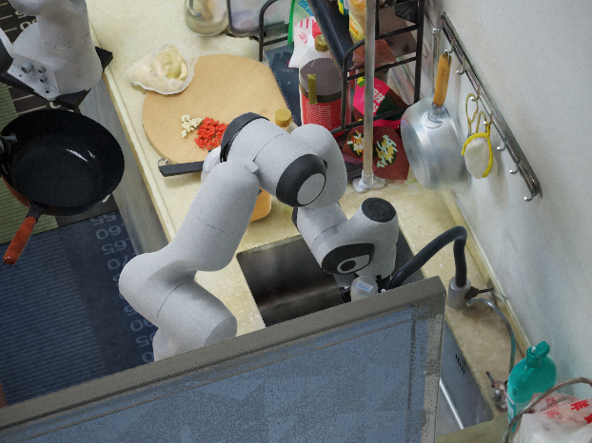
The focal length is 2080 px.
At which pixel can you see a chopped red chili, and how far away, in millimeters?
[211,129], 4508 millimeters

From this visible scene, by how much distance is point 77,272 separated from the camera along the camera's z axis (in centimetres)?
531.6

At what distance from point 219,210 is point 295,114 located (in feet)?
2.77

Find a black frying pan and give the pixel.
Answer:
[49,169]

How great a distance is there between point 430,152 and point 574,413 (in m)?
0.71

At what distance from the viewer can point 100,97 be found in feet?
16.54

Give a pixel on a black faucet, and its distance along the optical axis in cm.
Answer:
(457,296), 421.3 cm

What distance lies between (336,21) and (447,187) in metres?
0.41

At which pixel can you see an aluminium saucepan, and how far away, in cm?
(432, 137), 416.2 cm

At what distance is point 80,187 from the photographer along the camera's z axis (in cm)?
450.5

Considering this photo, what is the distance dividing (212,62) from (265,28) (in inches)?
5.67

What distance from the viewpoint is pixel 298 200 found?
3739mm

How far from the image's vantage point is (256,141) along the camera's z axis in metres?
3.76

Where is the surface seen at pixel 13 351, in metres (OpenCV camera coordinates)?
(-0.702, 0.323, 5.175)

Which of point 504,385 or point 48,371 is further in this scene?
point 48,371

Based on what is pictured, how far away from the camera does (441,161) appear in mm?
4168

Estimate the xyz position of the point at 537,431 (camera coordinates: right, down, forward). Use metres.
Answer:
(0.425, 0.370, 3.665)

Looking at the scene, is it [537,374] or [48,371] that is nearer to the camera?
[537,374]

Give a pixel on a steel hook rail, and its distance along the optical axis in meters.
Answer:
(535, 185), 3.782 meters

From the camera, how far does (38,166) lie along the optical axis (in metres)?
4.52

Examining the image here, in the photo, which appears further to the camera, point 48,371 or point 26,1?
point 48,371

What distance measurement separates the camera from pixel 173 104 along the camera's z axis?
457.0 cm
